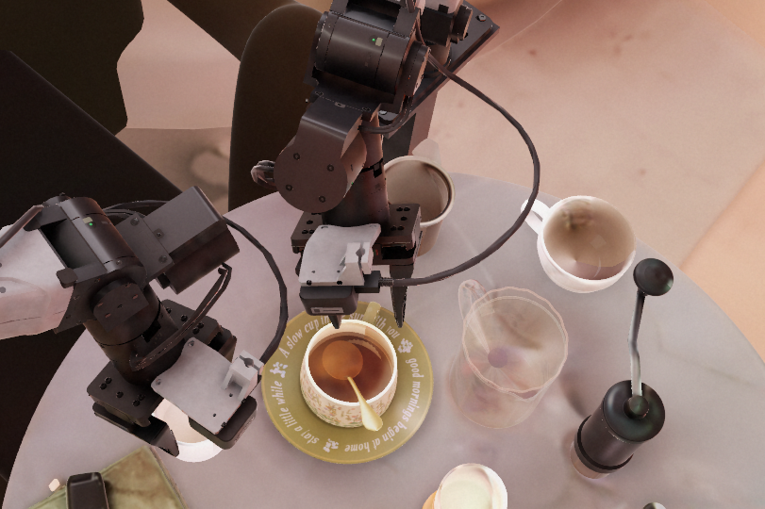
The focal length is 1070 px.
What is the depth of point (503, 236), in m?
0.844
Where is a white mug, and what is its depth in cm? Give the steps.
Pixel: (587, 237)
Endpoints: (569, 197), (602, 289)
Size in the image = √((602 - 569)² + (289 - 197)²) = 98 px
Physical size ≈ 10.4 cm
Depth = focal length × physical size / size in the image = 1070 × 10.4 / 98 = 113.6 cm
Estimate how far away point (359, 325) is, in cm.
103.9
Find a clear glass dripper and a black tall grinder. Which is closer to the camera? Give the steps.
Clear glass dripper: pixel (515, 316), depth ≈ 102.5 cm
Black tall grinder: pixel (621, 420), depth ≈ 93.1 cm
Comparison: 93.1 < 102.5
Closer: black tall grinder
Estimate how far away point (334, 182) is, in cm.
78.5
